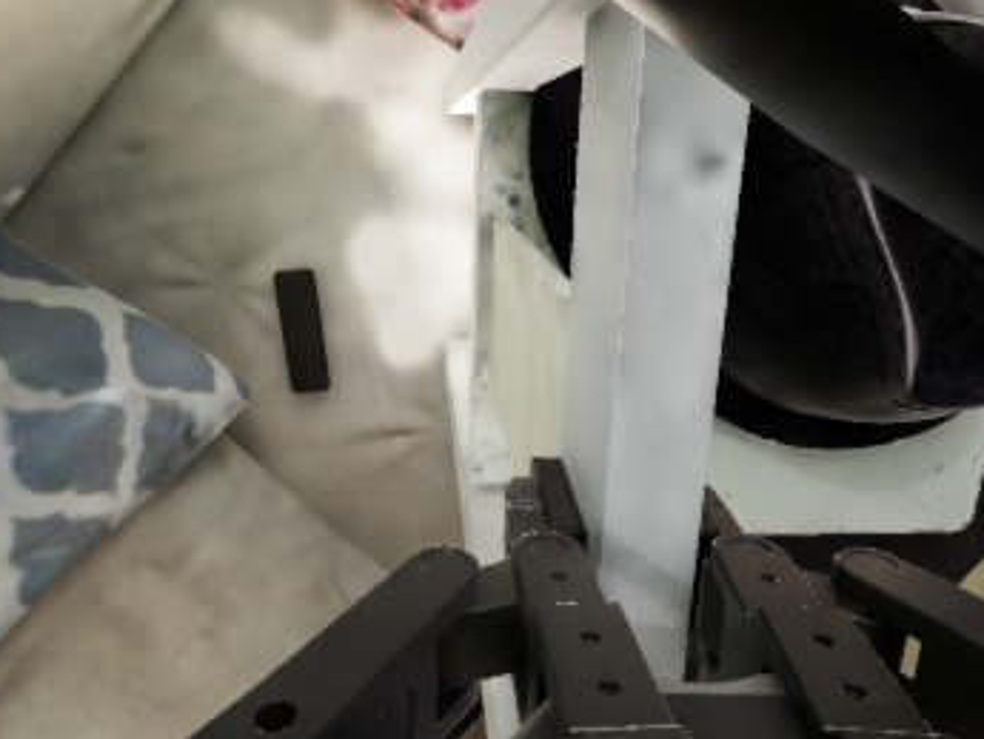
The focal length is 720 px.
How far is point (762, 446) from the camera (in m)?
0.393
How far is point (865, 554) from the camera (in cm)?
12.0
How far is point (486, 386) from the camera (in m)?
0.372
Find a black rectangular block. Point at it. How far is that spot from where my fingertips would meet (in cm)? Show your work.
Where the fingertips would meet: pixel (600, 496), depth: about 16.9 cm
Black rectangular block: pixel (292, 292), depth: about 67.9 cm
Forward = object depth - fingertip depth = 67.9 - 16.9 = 51.0 cm
Right of the fingertips: about -19.4 cm
Down from the fingertips: about -9.0 cm
Total distance = sqrt(forward^2 + right^2 + down^2) = sqrt(51.0^2 + (-19.4)^2 + (-9.0)^2) = 55.3 cm
